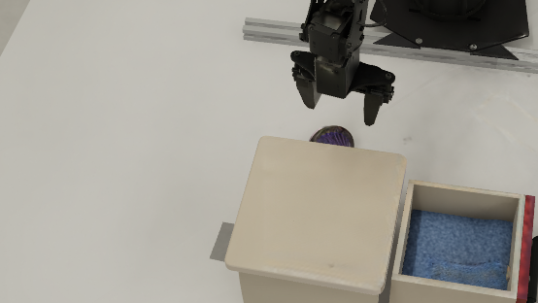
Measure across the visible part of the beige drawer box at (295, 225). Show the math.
True size ≈ 14.8 cm
Opposite edges: (237, 214), (392, 243)
Apparent size = √((392 - 237)² + (243 - 214)²) = 158 px
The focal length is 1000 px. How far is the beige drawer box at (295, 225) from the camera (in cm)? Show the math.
Distance from the camera = focal length · true size / apparent size = 1000 · 14.8 / 158 = 93.7 cm
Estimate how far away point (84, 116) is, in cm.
116.4
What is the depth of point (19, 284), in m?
1.031
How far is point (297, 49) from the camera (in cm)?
121.4
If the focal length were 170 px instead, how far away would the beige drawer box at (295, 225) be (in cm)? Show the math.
Distance from the camera = focal length · true size / apparent size = 170 · 14.8 / 158 = 15.9 cm
